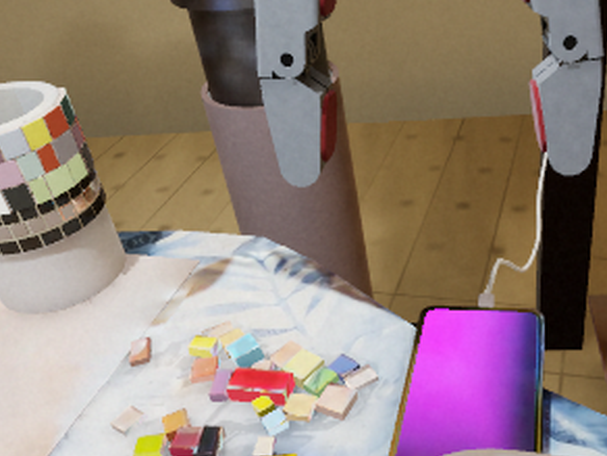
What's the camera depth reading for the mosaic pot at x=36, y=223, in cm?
51.2 centimeters.

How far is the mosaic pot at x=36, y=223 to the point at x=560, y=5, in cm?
37.9 centimeters.

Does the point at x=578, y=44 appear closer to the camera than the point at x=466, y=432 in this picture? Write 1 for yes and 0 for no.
1

